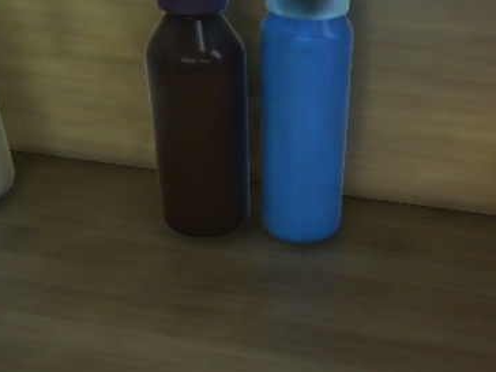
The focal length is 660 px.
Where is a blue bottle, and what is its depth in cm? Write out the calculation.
Position in the image: (315, 104)
Edge pixels: (260, 126), (347, 126)
Apparent size = 347 - 260 = 87 px
True size ≈ 3.9 cm
Depth = focal length · true size / apparent size = 660 · 3.9 / 87 = 29.6 cm
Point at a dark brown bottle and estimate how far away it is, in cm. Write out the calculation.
Position in the image: (210, 100)
Edge pixels: (194, 15), (201, 238)
Apparent size = √((201 - 194)² + (238 - 15)²) = 223 px
True size ≈ 10.3 cm
Depth = focal length · true size / apparent size = 660 · 10.3 / 223 = 30.5 cm
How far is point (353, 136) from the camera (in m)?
0.342
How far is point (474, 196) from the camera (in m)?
0.349
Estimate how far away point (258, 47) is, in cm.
32.4
